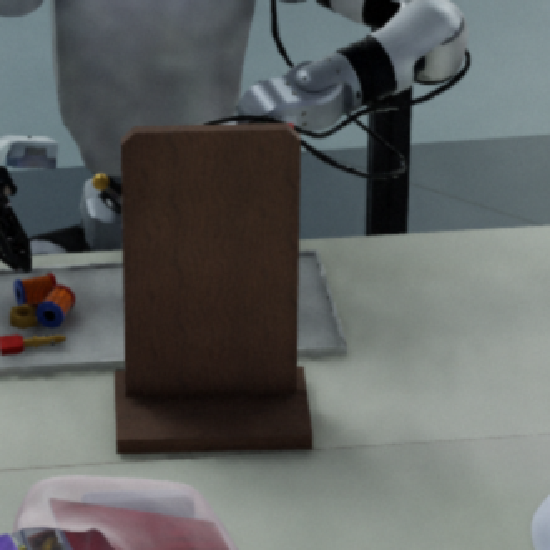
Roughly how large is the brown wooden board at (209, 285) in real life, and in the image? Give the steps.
Physical span ≈ 31.0 cm
Endpoints: (206, 124), (214, 451)
Span in the image = √((214 − 206)² + (451 − 124)²) = 327 px
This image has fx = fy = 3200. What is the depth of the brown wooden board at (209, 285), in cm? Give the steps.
Depth = focal length × physical span ÷ span in the image = 3200 × 31.0 ÷ 327 = 303.4 cm
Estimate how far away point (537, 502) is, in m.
2.903
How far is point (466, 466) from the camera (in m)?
2.957
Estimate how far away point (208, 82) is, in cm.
327.9
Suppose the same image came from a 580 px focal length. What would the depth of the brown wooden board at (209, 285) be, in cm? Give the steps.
Depth = focal length × physical span ÷ span in the image = 580 × 31.0 ÷ 327 = 55.0 cm
